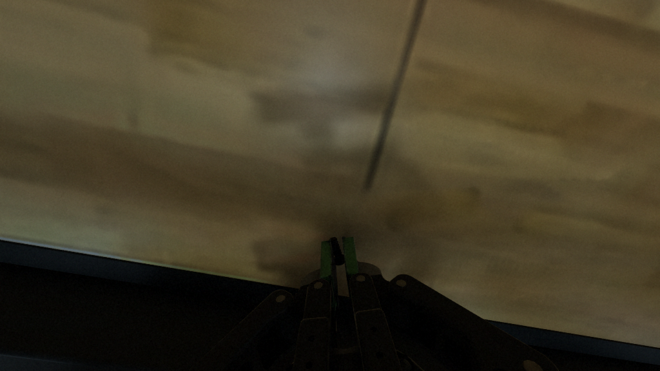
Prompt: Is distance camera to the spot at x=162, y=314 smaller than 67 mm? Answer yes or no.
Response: No.

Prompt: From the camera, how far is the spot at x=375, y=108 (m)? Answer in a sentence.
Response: The distance between the lens and the spot at x=375, y=108 is 0.138 m.

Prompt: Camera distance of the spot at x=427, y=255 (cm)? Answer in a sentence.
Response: The z-distance from the camera to the spot at x=427, y=255 is 17.5 cm.

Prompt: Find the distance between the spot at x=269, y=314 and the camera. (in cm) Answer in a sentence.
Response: The range from the camera to the spot at x=269, y=314 is 10.0 cm.

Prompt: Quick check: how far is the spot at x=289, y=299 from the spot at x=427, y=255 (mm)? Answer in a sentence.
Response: The distance separating the spot at x=289, y=299 and the spot at x=427, y=255 is roughly 119 mm.

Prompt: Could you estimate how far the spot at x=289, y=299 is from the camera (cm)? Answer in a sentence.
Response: The spot at x=289, y=299 lies at roughly 10.6 cm from the camera.

